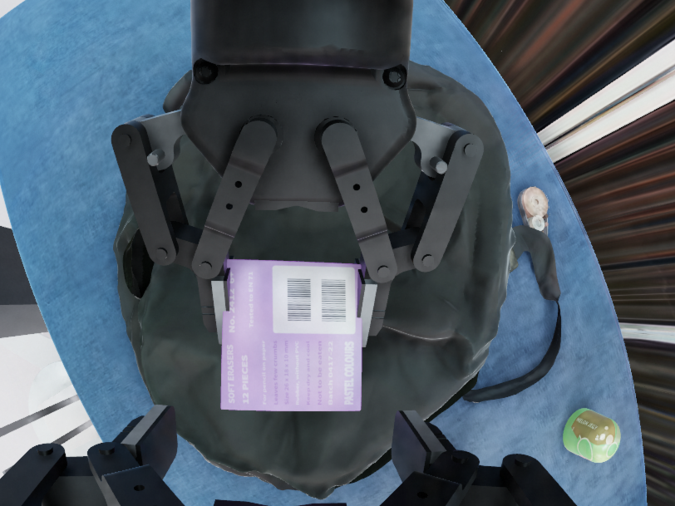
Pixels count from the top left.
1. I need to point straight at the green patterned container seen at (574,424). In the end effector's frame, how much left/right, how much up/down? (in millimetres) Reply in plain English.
In the gripper frame, pointing the fingers straight at the green patterned container seen at (574,424) calls for a shift of 325 millimetres to the right and 109 millimetres down.
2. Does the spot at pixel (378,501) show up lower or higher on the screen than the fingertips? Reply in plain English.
The spot at pixel (378,501) is lower in the image.
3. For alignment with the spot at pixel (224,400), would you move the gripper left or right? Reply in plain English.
To center on the spot at pixel (224,400), the arm must translate left.
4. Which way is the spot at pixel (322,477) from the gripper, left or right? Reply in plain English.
Aligning the TCP with the spot at pixel (322,477) requires a shift to the right.
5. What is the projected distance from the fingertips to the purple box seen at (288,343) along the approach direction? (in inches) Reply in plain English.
Ignoring sideways offset, the purple box seen at (288,343) is ahead of the fingertips along the gripper's axis by 0.9 inches.
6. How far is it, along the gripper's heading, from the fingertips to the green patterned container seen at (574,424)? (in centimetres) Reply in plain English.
Depth-wise, along the approach, the green patterned container seen at (574,424) lies in front of the fingers by 18.6 centimetres.
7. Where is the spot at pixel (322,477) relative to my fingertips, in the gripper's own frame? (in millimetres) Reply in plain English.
The fingertips will meet the spot at pixel (322,477) after a gripper-frame move of 27 millimetres to the right, 99 millimetres down and 119 millimetres forward.
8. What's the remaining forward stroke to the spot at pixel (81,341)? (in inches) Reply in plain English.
Looking down the gripper's axis, the fingertips are behind the spot at pixel (81,341) by 8.3 inches.
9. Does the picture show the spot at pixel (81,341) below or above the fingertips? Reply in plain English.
The spot at pixel (81,341) appears above the fingertips in the picture.
